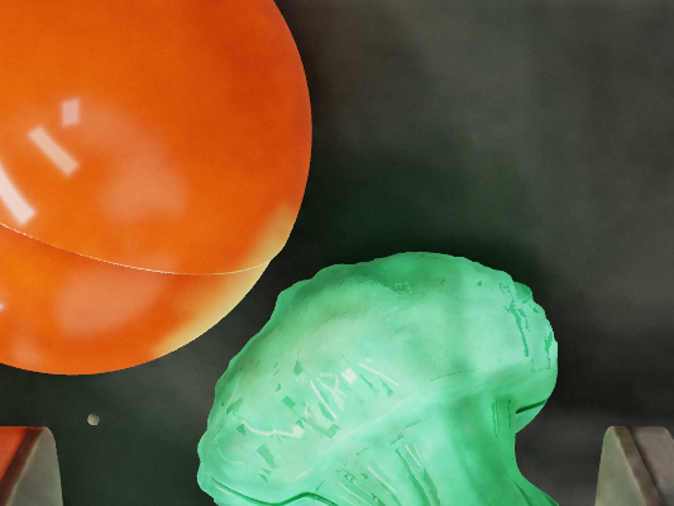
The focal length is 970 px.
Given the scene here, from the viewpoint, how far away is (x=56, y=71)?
88 millimetres

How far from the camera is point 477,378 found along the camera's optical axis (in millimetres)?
131

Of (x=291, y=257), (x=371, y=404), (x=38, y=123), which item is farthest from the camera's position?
(x=291, y=257)

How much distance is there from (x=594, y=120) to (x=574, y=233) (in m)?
0.021

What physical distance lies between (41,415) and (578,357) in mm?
92

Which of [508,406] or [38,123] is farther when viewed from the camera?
[508,406]

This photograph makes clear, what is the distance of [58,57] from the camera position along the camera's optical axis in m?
0.089

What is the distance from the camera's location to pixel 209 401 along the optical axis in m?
0.180

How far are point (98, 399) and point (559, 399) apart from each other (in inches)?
3.26

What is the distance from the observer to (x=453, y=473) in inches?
5.20

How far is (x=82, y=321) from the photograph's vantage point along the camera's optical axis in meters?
0.100

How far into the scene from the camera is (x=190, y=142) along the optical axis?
0.093 m

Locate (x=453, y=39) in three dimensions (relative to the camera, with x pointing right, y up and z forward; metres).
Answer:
(0.016, 0.029, 0.131)

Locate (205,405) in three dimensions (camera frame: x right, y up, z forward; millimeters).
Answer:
(-24, -28, 180)

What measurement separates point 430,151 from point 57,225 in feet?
0.225

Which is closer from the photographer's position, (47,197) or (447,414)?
(47,197)

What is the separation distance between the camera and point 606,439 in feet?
0.385
